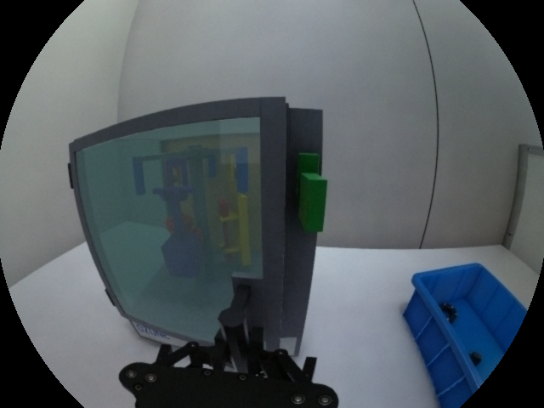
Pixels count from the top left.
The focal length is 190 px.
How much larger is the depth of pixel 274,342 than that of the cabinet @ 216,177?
It's 0.034 meters deeper.
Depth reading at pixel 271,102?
0.081 meters from the camera.
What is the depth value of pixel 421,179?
Pixel 421,179 sits about 0.353 meters away.
